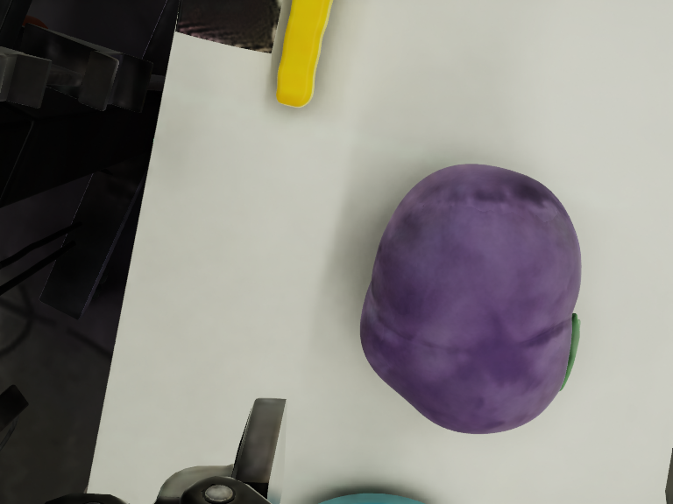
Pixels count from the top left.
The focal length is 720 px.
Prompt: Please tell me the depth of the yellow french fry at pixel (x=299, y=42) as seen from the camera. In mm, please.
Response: The depth is 236 mm.

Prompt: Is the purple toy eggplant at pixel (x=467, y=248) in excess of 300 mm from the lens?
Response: No.

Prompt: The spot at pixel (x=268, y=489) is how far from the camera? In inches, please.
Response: Approximately 4.8 in.

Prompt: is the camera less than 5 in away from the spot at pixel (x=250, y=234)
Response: No.

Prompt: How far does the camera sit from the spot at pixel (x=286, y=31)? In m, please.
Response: Close to 0.237 m.

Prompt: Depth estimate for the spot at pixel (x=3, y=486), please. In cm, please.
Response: Looks like 119.0 cm.

